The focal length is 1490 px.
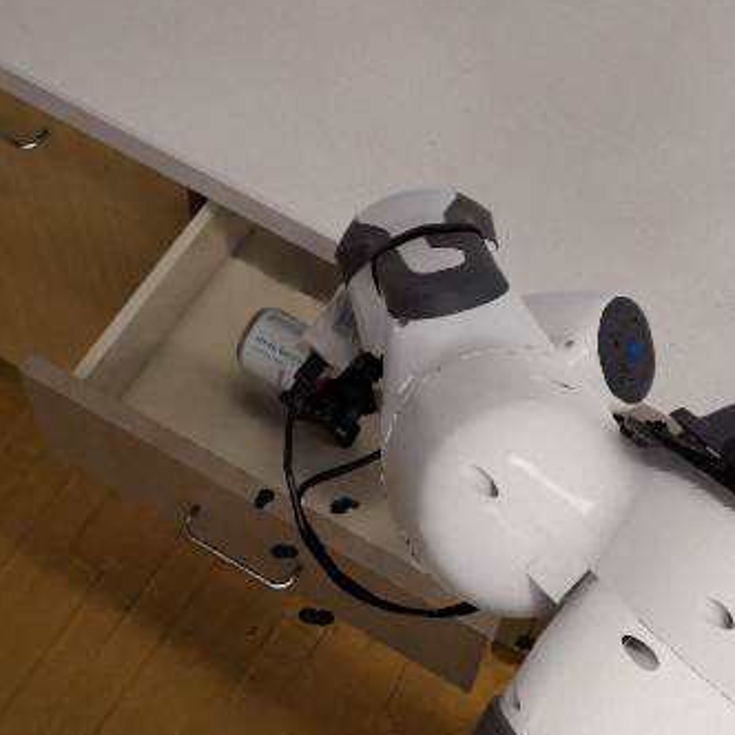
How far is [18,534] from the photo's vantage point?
200.2 cm

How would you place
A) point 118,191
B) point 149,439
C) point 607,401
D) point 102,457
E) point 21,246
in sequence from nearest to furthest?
point 607,401 < point 149,439 < point 102,457 < point 118,191 < point 21,246

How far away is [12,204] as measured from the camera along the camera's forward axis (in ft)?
5.203

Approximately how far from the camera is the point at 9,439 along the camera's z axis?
206.7 cm

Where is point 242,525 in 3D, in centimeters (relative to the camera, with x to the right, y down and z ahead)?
(-10.2, 12.9, 120.8)

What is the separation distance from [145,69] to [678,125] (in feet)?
1.523

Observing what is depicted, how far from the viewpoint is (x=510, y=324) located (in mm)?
713

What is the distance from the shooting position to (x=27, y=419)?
208.3 centimetres

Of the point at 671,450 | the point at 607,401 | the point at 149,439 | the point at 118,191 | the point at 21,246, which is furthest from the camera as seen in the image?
the point at 21,246

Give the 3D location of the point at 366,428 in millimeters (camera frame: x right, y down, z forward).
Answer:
(-1, 54, 1318)

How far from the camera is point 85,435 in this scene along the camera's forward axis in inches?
48.76

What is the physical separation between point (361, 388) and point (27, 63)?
0.441 meters

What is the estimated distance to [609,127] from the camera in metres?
1.281

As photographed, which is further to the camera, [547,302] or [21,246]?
[21,246]

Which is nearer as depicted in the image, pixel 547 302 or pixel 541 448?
pixel 541 448

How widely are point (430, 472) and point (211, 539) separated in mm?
719

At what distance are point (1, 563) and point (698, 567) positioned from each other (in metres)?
1.589

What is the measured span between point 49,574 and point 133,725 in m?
0.236

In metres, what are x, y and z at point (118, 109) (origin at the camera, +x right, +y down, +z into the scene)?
(-0.212, -0.219, 1.268)

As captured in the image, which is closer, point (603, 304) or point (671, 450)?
point (671, 450)

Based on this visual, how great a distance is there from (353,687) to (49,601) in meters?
0.415

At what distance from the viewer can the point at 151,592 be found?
1.971 metres

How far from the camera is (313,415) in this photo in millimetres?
1118
